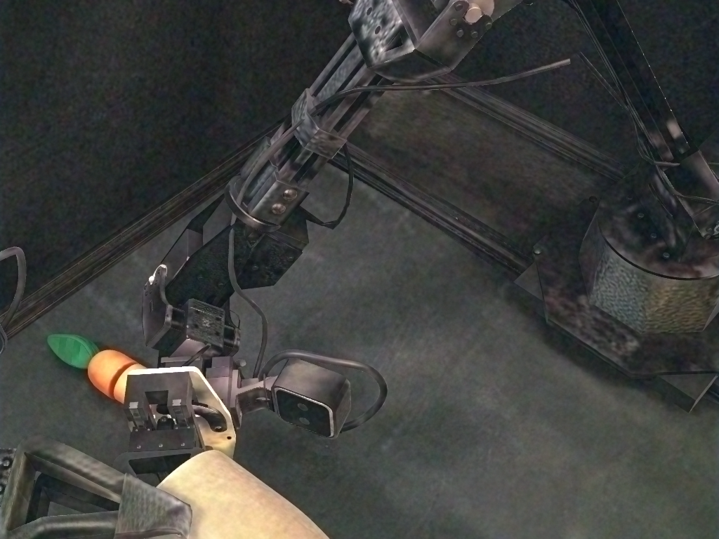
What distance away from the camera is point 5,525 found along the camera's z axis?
0.344m

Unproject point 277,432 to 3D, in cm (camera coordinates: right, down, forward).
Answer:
(-7.0, 14.0, 69.3)

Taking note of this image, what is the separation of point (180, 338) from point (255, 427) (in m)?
0.179

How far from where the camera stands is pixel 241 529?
1.240 ft

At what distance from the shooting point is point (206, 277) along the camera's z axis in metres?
0.571

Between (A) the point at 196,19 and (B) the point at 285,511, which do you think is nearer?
(B) the point at 285,511

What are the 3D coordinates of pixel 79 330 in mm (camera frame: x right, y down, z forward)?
(-266, 58, 769)

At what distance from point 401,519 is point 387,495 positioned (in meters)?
0.023

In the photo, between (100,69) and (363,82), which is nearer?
(363,82)

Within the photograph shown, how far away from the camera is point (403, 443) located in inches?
26.87

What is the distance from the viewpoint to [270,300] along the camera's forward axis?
78.5 centimetres

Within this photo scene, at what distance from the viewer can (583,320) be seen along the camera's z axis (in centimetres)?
70.8

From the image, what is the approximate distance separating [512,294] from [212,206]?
0.314 m

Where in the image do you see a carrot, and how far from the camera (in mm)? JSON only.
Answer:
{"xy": [108, 378], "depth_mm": 692}

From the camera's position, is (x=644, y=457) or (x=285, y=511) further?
(x=644, y=457)

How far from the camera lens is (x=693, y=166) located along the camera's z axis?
585 millimetres

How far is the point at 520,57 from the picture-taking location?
0.939 metres

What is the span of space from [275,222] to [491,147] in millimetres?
441
